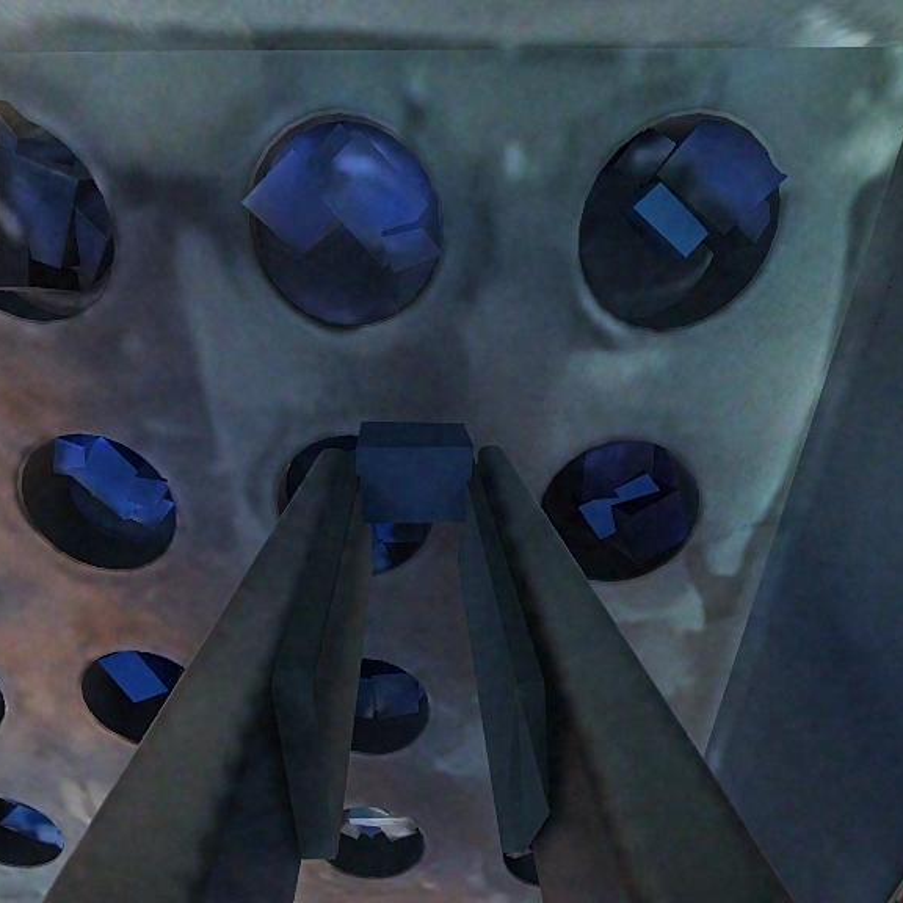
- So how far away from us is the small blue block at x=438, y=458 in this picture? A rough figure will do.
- 6 cm, roughly.
